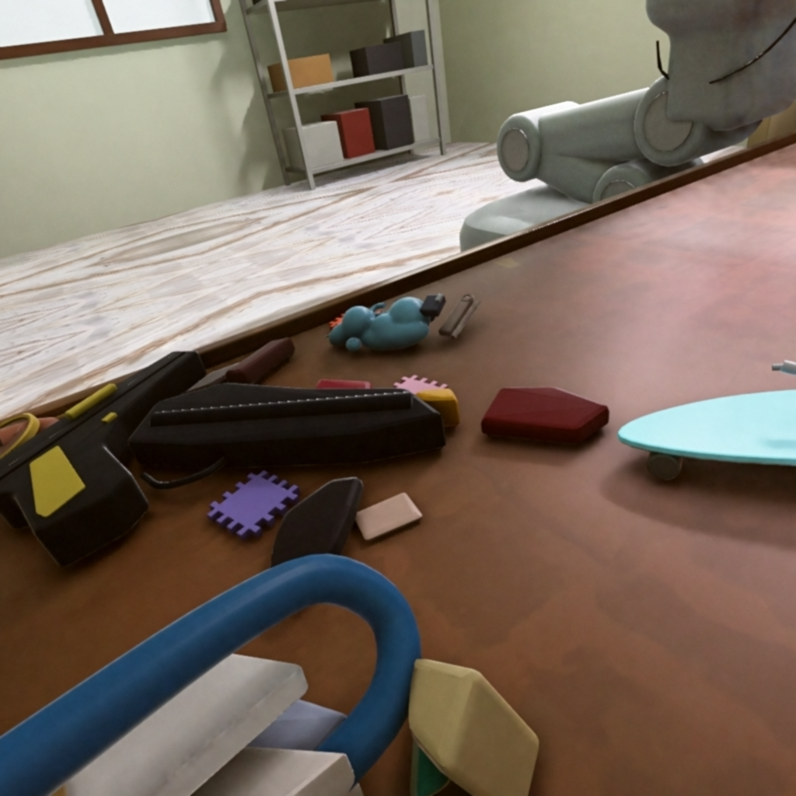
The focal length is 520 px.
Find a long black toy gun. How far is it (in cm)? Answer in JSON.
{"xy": [256, 430], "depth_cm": 32.5}
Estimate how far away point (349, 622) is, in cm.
22.9
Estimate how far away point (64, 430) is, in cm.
35.0
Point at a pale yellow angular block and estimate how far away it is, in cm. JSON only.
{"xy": [459, 731], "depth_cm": 13.3}
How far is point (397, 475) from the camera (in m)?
0.31
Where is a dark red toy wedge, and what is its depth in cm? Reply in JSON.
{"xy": [576, 413], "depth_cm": 30.5}
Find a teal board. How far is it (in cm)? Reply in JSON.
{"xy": [769, 419], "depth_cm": 26.6}
